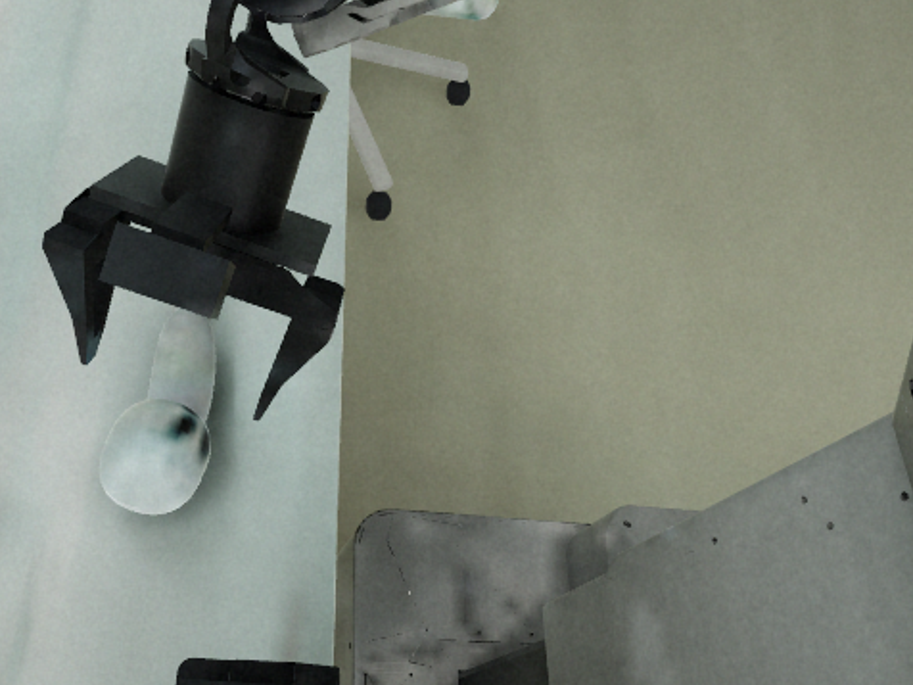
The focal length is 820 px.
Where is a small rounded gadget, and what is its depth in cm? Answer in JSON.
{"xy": [171, 425], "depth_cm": 43.0}
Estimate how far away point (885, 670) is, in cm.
35.8
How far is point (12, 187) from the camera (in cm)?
53.5
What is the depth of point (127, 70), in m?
0.598
